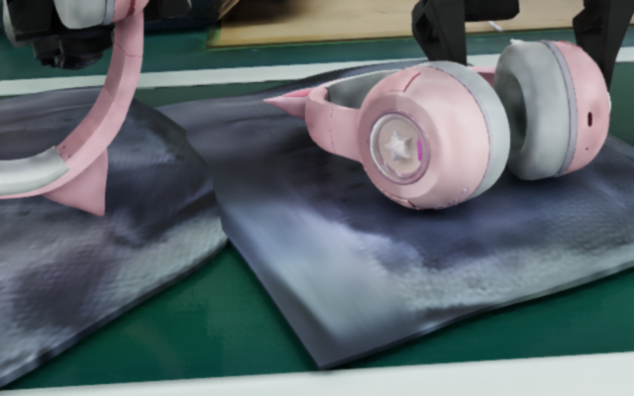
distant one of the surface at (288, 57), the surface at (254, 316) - The surface at (288, 57).
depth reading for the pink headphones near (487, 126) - 0.517 m.
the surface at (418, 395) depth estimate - 0.409 m.
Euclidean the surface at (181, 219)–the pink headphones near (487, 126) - 0.193 m.
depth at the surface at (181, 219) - 0.559 m.
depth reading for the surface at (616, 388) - 0.408 m.
